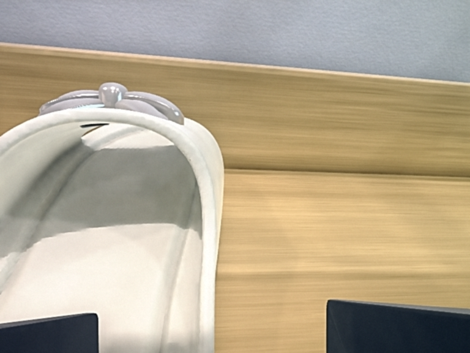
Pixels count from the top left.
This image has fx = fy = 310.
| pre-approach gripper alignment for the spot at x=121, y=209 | left: 5.0 centimetres, up: 2.0 centimetres |
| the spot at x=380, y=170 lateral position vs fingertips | right: 13.2 centimetres |
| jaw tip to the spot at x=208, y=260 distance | 2.9 centimetres |
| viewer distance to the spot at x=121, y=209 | 14.9 centimetres |
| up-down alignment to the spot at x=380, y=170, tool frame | up: 3.8 centimetres |
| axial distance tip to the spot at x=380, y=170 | 19.5 centimetres |
